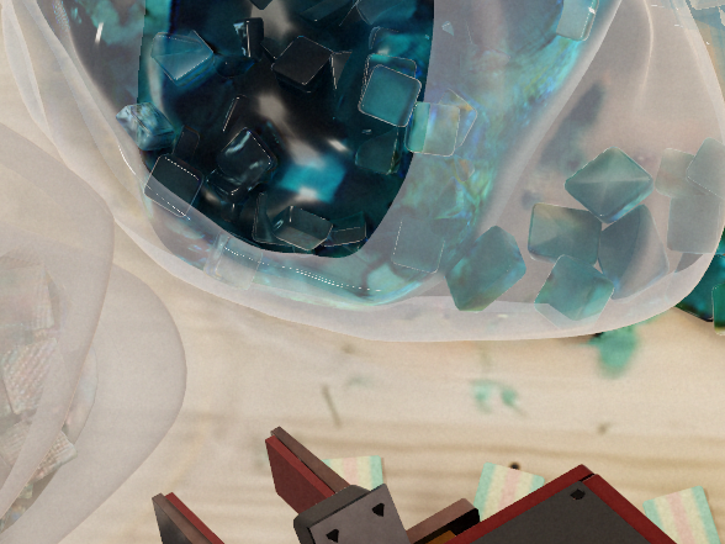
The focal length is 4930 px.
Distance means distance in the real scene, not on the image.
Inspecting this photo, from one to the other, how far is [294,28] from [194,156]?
54mm

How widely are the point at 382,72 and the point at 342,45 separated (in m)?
0.031

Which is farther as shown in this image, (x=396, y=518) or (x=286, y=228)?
(x=286, y=228)

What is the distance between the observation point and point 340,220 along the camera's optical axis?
1.599 metres

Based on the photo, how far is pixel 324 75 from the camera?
5.269ft

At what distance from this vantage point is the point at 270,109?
161.2 centimetres

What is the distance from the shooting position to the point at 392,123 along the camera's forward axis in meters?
1.581

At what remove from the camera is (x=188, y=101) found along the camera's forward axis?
1611 millimetres

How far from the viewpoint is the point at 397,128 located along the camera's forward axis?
159.4cm

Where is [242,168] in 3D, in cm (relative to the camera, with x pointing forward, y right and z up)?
(160.5, -3.9, 3.4)

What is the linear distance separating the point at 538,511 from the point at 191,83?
0.743 ft

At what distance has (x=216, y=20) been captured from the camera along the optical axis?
5.313 ft

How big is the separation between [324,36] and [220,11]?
36 millimetres

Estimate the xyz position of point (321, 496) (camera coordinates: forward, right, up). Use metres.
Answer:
(1.498, -0.013, -0.068)

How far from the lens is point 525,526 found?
4.786 ft

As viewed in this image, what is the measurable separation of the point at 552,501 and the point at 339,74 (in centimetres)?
19.9

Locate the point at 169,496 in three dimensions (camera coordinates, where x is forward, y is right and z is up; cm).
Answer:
(150.5, -5.9, -6.8)

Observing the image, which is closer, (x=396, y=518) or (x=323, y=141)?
(x=396, y=518)

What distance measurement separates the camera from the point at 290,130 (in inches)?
63.31
